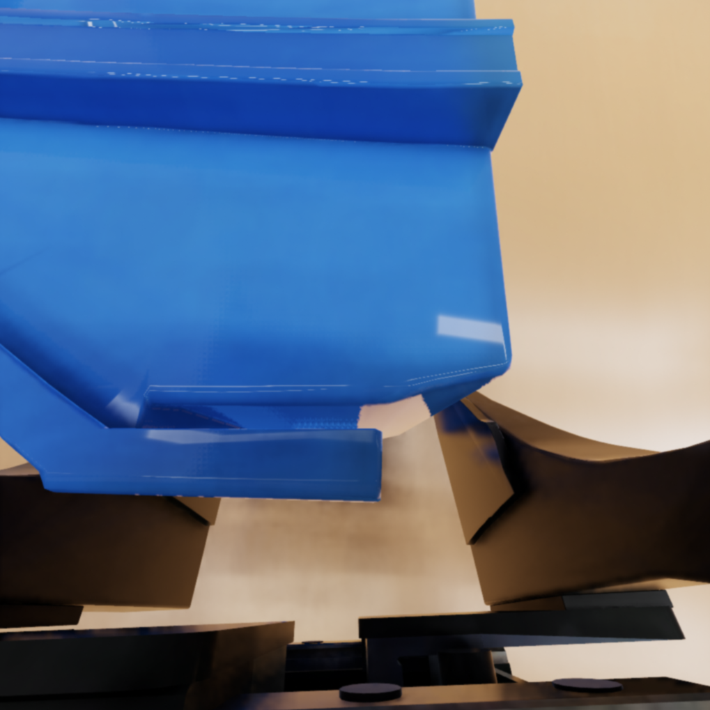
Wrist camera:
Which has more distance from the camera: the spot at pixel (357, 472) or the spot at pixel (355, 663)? The spot at pixel (355, 663).
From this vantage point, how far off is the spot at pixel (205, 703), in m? Around 0.028 m.
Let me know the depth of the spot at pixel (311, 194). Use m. Around 0.060 m.
